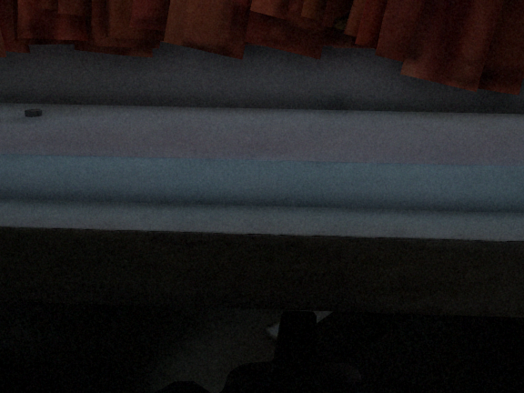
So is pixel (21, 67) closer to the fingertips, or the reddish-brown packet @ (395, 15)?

The reddish-brown packet @ (395, 15).

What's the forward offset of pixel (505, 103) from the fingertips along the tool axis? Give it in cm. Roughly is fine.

~8 cm.

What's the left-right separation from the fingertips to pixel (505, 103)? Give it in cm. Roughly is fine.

Right by 9 cm.

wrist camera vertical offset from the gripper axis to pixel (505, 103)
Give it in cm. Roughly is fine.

Up by 7 cm.

